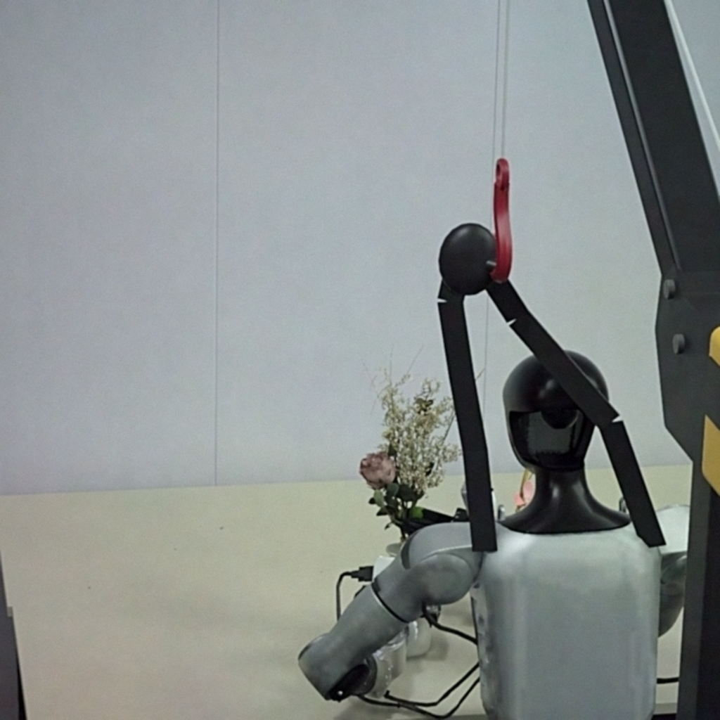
Query: is the spot at pixel [211, 266] behind the flower bouquet at [376, 478] depth-wise
Write 1 for yes and 0 for no.
Result: 1
Query: What depth does the camera see the spot at pixel [148, 524] at (m)?
Result: 3.97 m
Query: Does the spot at pixel [614, 396] fall at a range of less than 10 m from the camera? Write 1 for yes and 0 for no.
Result: 1
